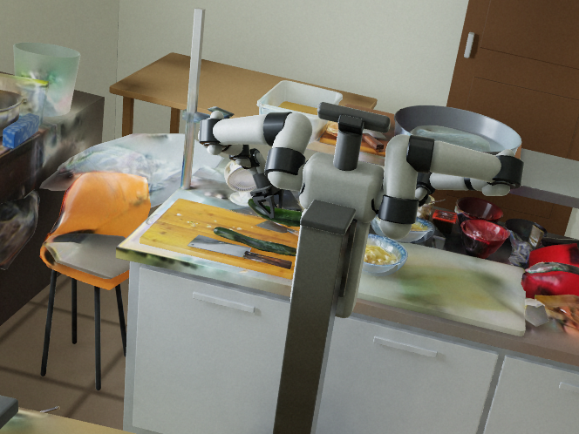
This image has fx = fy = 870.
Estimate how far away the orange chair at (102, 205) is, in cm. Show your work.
Physical span ≈ 32.9 cm
Edge pixels: (61, 208), (149, 202)
Apparent span = √((149 - 61)² + (208 - 202)²) = 88 px
Depth = focal length · physical span / apparent span = 870 · 32.9 / 88 = 325.3 cm
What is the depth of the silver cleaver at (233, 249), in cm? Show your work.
Physical span ≈ 32.7 cm
Edge pixels: (192, 240), (292, 263)
Apparent span = √((292 - 192)² + (263 - 240)²) = 103 px
Depth = focal length · physical span / apparent span = 870 · 32.7 / 103 = 276.2 cm
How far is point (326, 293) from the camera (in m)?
2.106
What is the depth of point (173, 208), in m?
2.885
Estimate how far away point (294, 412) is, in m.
2.281
